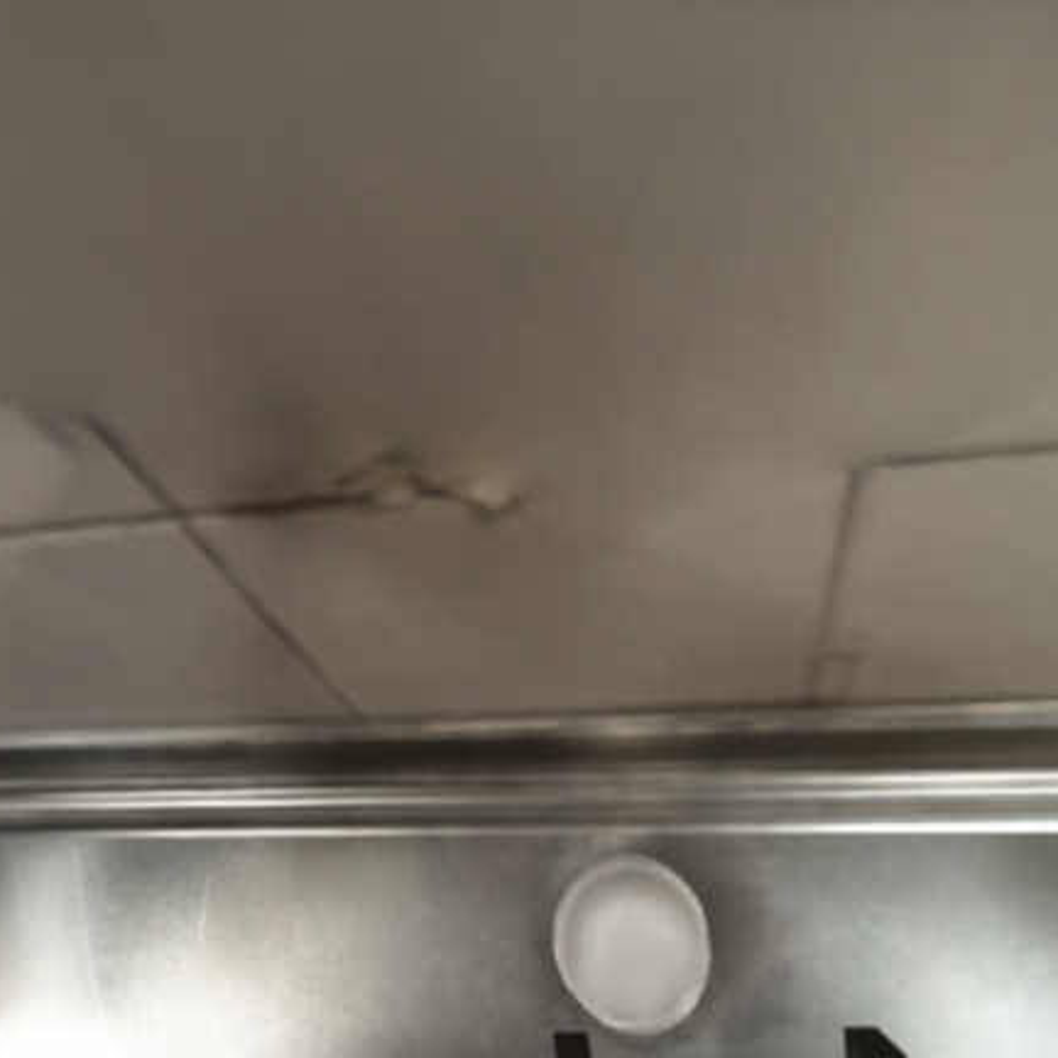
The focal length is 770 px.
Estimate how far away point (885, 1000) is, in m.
0.272
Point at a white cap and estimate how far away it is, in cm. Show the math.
Position in the image: (655, 958)
Endpoints: (553, 944), (707, 944)
Span in pixels = 707 - 553 = 154 px
True span ≈ 5.5 cm
Depth = focal length · true span / span in pixels = 770 · 5.5 / 154 = 27.5 cm
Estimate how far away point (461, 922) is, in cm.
31.7
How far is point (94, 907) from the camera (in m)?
0.352
